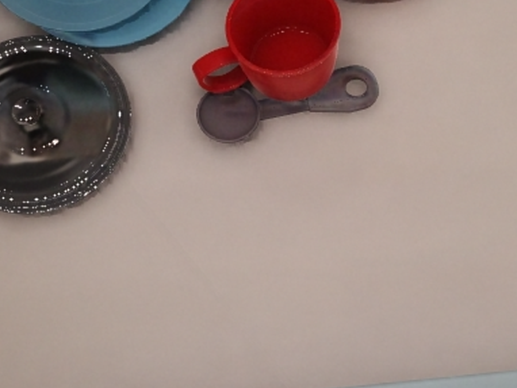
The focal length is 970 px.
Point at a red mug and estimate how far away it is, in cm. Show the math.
Pixel: (295, 30)
Edge pixels: (224, 30), (338, 44)
Span in the image = √((338 − 224)² + (44 − 30)²) = 115 px
Real span ≈ 5.5 cm
Depth = focal length × real span / span in the image = 970 × 5.5 / 115 = 46.4 cm
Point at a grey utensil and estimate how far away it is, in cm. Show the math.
Pixel: (241, 108)
Edge pixels: (197, 121), (378, 88)
Span in the image = √((378 − 197)² + (121 − 88)²) = 184 px
Real span ≈ 9.4 cm
Depth = focal length × real span / span in the image = 970 × 9.4 / 184 = 49.6 cm
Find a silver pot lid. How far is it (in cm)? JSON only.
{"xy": [45, 145], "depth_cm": 47.6}
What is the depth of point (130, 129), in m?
0.485
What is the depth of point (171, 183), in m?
0.484
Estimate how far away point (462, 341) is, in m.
0.468
